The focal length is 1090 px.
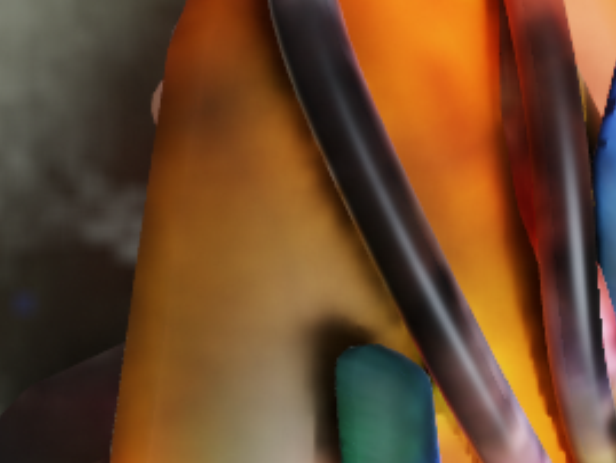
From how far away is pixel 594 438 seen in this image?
12.0cm

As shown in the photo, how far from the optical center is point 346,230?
4.54 inches

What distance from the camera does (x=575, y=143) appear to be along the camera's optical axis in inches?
4.44

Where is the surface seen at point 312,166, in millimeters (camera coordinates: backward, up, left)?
(-115, 7, -1)

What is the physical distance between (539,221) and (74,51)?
152mm

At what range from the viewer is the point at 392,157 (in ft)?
0.350

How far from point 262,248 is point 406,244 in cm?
1.6

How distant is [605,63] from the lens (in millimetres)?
160

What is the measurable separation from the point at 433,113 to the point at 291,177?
0.057 feet

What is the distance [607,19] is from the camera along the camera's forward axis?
160 mm

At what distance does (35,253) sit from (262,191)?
14.2 cm

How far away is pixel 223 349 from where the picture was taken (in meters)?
0.113

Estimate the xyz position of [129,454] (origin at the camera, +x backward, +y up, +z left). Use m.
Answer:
(-0.113, -0.022, 0.017)

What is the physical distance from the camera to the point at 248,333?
0.372 ft

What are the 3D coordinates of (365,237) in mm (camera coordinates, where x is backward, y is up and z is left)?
(-108, -1, -6)

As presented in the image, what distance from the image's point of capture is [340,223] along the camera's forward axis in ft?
0.378
